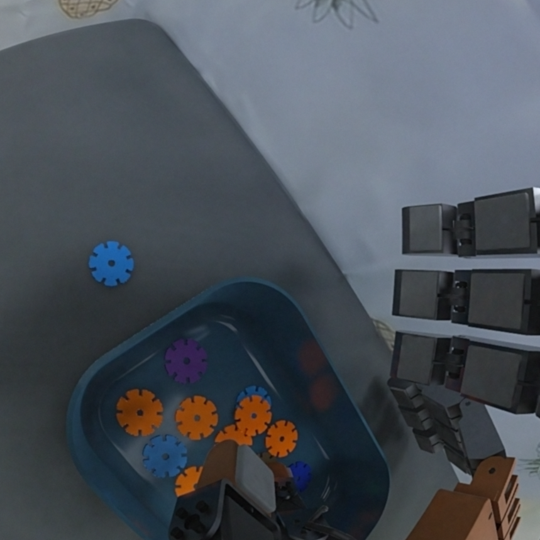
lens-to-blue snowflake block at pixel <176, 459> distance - 18.1 centimetres
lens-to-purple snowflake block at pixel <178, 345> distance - 20.7 centimetres
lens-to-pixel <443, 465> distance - 36.6 centimetres
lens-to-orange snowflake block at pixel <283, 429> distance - 23.3 centimetres
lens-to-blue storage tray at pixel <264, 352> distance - 24.0 centimetres
